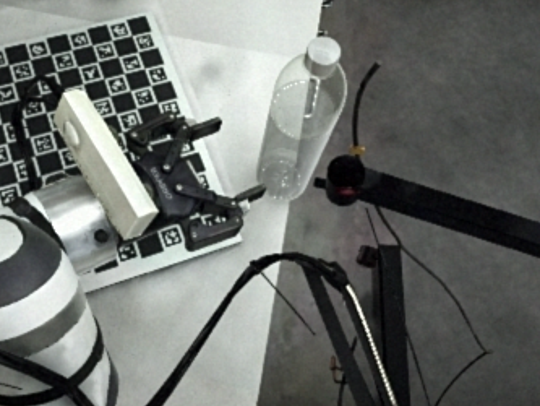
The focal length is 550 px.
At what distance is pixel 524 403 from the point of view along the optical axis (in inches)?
61.26

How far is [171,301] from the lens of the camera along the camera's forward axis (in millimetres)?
686

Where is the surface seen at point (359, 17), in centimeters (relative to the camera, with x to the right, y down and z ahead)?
(29.8, -64.2, 195.9)

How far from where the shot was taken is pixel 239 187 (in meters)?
0.75

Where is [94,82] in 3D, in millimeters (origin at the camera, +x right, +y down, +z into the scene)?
(-253, -171, 768)

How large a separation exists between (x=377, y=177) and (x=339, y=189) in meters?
0.04

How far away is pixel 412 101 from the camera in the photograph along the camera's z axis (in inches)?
73.26

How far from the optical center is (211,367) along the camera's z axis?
2.178ft

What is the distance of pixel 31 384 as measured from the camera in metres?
0.38

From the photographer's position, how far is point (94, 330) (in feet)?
1.41

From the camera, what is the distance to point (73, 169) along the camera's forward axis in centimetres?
71.3

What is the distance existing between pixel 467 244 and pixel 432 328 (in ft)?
0.94

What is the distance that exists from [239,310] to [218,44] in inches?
15.78
